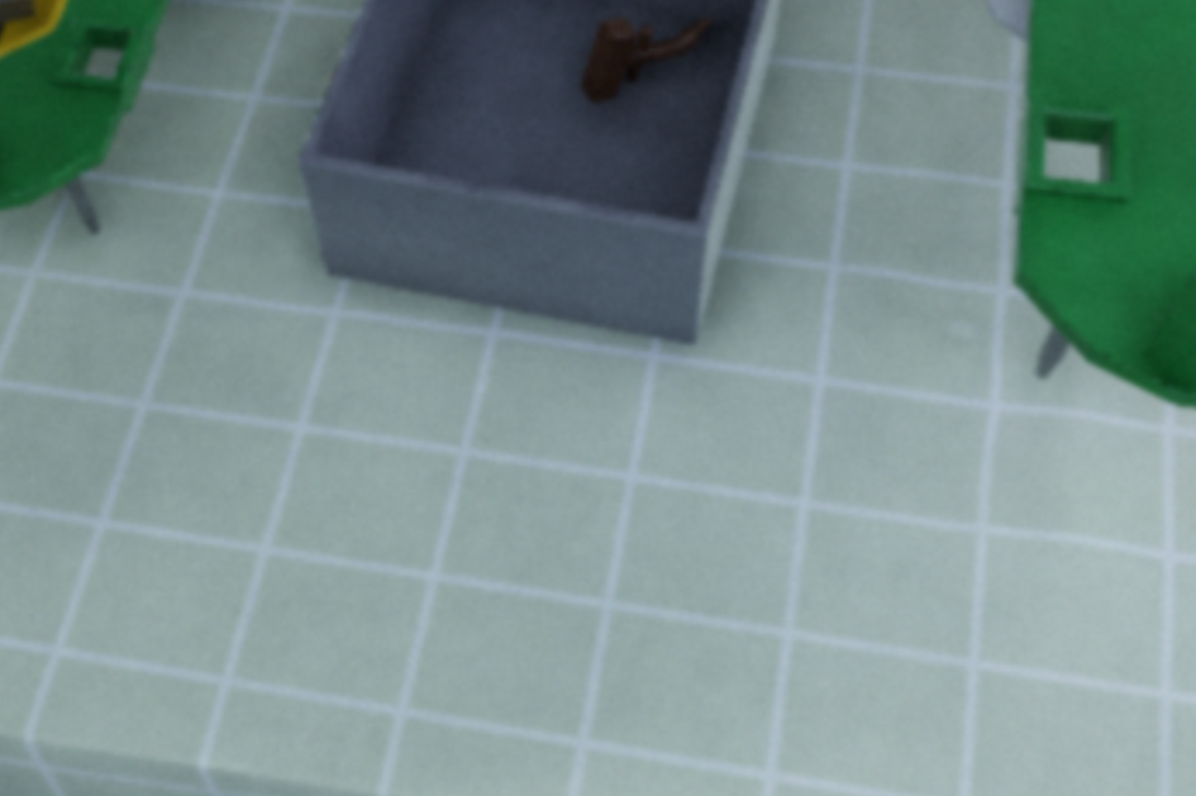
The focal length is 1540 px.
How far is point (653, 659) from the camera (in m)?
0.398
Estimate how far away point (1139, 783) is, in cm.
37.6
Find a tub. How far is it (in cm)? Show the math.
Location: (549, 174)
Endpoints: (345, 48), (751, 126)
Apparent span = √((751 - 345)² + (126 - 48)²) = 413 px
Real span ≈ 11.5 cm
Depth = focal length · real span / apparent span = 1540 · 11.5 / 413 = 42.9 cm
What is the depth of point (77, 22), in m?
0.448
